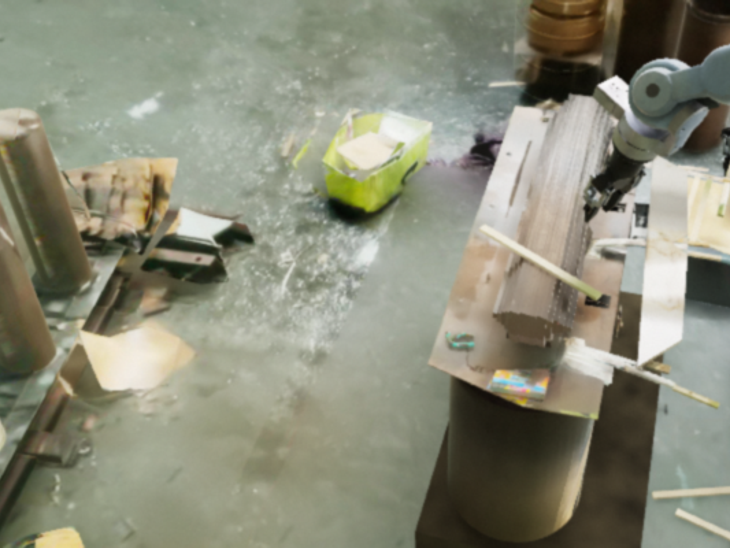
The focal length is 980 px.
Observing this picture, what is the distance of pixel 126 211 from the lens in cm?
246.0

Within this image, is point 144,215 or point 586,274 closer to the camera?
point 586,274

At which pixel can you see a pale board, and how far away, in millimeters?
(674, 185), 1851 millimeters

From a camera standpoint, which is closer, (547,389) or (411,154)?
(547,389)

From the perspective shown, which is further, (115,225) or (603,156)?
(115,225)

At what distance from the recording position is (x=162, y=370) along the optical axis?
7.573 feet

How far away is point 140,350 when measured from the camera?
2339 mm

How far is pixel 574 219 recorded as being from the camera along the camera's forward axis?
1.690 meters

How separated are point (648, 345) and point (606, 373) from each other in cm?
8.3

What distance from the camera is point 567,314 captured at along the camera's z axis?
1.563 m

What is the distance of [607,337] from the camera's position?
162.8 centimetres

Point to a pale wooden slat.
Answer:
[507,240]

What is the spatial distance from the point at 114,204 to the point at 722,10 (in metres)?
1.735

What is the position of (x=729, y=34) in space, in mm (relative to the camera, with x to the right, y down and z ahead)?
(962, -631, 2584)

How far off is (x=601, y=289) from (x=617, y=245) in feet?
0.325

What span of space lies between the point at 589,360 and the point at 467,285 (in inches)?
10.27

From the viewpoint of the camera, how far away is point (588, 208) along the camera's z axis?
155.1 cm

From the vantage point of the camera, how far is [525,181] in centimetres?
193.1

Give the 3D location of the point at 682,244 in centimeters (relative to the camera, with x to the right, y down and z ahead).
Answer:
(55.9, -5.2, 172.3)
